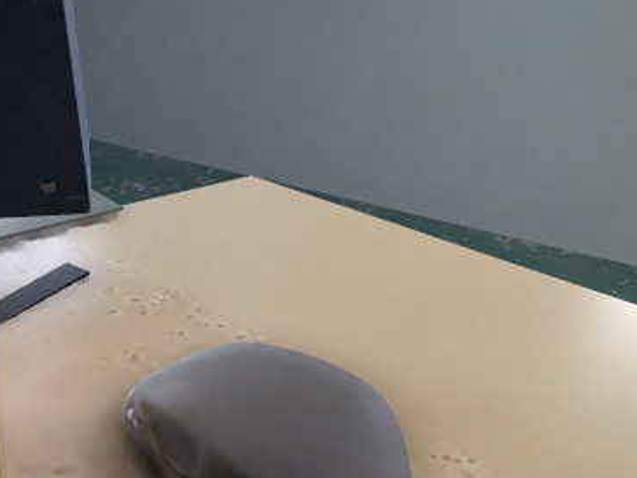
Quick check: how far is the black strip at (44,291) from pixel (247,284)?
About 124 mm.
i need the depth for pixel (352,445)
About 231 mm.
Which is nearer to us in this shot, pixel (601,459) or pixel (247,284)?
Pixel (601,459).
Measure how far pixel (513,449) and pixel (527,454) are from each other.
About 6 mm.
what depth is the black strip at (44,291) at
About 373 mm.
